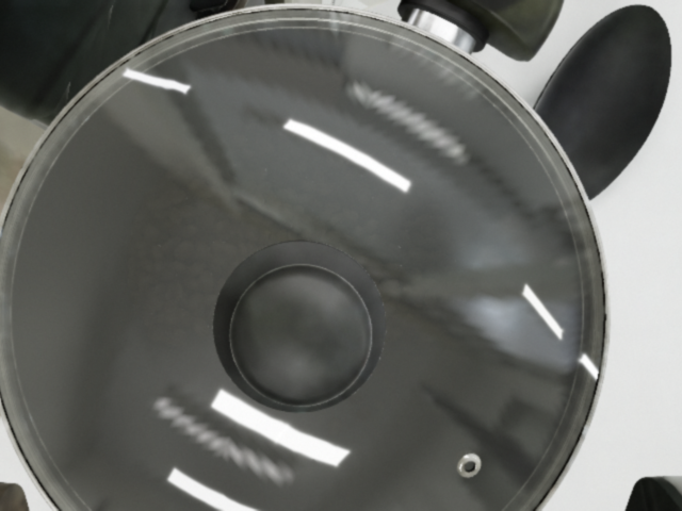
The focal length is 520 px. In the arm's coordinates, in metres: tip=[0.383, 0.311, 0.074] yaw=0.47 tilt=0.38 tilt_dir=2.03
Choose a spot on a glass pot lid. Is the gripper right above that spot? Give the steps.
Glass pot lid: pixel (162, 352)
Where the gripper would land: (308, 360)
Offset right in the picture ~ -0.051 m
Offset up in the picture ~ -0.003 m
Picture right, in the arm's axes = (cos(yaw), sin(yaw)) = (cos(0.47), sin(0.47)) = (0.892, 0.453)
Picture up, in the arm's axes = (-sin(yaw), cos(yaw)) = (-0.453, 0.892)
Move = offset right * picture right + offset up * picture up = -0.051 * (0.892, 0.453) + (-0.003) * (-0.453, 0.892) = (-0.044, -0.026) m
Target = tip + move = (0.383, 0.311) + (-0.044, -0.026) = (0.339, 0.285) m
Distance to move = sqrt((-0.044)**2 + (-0.026)**2) = 0.051 m
Lined up (within 0.02 m)? 0.051 >= 0.02, so no
